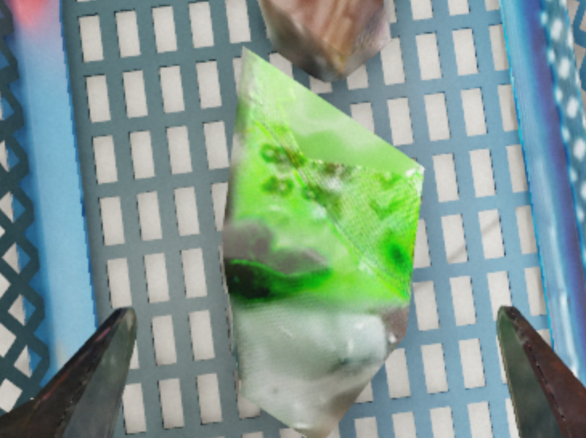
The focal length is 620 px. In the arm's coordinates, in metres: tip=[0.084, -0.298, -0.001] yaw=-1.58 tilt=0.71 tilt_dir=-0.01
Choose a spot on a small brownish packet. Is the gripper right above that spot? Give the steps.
Small brownish packet: at (312, 10)
Spot straight below the gripper: (320, 290)
Error right in the image ≈ -0.003 m
Error up in the image ≈ 0.107 m
Image right, in the arm's axes = (cos(yaw), sin(yaw)) = (cos(-1.58), sin(-1.58)) = (-0.009, -1.000)
Image up, in the arm's axes = (-sin(yaw), cos(yaw)) = (1.000, -0.009)
Move = error right × image right + error up × image up = -0.003 × (-0.009, -1.000) + 0.107 × (1.000, -0.009) = (0.107, 0.002) m
Goal = tip + move = (0.084, -0.298) + (0.107, 0.002) = (0.191, -0.296) m
Length of the move = √(0.107² + 0.002²) = 0.107 m
Lined up (within 0.02 m)? 0.107 ≥ 0.02, so no
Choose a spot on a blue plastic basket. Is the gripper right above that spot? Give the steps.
Blue plastic basket: at (52, 121)
Spot straight below the gripper: (320, 290)
Error right in the image ≈ -0.116 m
Error up in the image ≈ 0.071 m
Image right, in the arm's axes = (cos(yaw), sin(yaw)) = (cos(-1.58), sin(-1.58)) = (-0.009, -1.000)
Image up, in the arm's axes = (-sin(yaw), cos(yaw)) = (1.000, -0.009)
Move = error right × image right + error up × image up = -0.116 × (-0.009, -1.000) + 0.071 × (1.000, -0.009) = (0.072, 0.115) m
Goal = tip + move = (0.084, -0.298) + (0.072, 0.115) = (0.156, -0.183) m
Length of the move = √(0.072² + 0.115²) = 0.136 m
Lined up (within 0.02 m)? 0.136 ≥ 0.02, so no
